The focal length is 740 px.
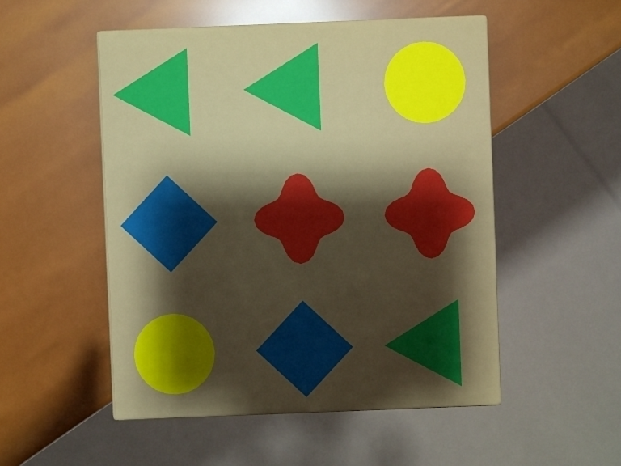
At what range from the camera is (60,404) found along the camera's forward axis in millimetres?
159

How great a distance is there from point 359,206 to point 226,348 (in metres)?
0.027

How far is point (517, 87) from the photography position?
0.159 metres

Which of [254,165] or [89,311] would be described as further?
[89,311]

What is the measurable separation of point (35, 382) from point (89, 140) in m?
0.053

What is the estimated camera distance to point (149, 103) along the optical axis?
0.340ft

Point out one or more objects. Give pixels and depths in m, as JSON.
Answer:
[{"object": "patterned cube", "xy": [282, 235], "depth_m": 0.104}]

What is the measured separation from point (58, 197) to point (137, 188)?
6.2 cm

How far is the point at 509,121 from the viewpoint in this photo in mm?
159

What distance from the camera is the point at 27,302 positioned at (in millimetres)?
159

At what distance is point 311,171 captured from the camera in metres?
0.104

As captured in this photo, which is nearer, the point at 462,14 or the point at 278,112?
the point at 278,112

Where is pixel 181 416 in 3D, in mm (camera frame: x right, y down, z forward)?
(-18, 26, 104)

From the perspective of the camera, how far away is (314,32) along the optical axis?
104 millimetres

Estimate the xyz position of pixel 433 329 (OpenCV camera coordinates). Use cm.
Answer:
(1.7, 1.4, 10.4)

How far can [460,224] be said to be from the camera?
104 mm

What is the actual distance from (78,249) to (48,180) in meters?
0.016
